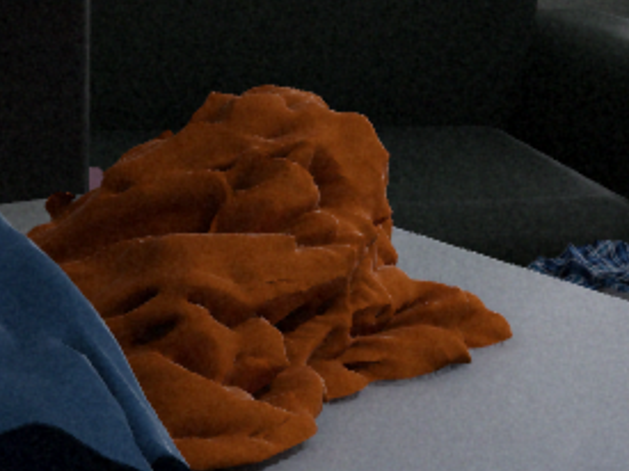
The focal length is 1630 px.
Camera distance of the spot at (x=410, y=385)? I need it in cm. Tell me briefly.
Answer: Somewhere near 82.5 cm.
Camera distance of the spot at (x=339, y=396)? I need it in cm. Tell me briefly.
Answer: Somewhere near 79.6 cm.
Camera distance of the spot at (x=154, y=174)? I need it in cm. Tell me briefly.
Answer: Somewhere near 82.6 cm.
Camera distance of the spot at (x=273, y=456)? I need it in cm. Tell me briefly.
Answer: Somewhere near 72.9 cm.
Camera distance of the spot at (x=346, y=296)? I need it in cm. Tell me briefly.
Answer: Somewhere near 82.2 cm.
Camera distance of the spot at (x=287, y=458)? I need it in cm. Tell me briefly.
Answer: Somewhere near 72.6 cm.
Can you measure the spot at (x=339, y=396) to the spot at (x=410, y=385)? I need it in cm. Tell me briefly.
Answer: Around 4.6 cm.
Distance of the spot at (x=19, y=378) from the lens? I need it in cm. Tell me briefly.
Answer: About 47.8 cm.
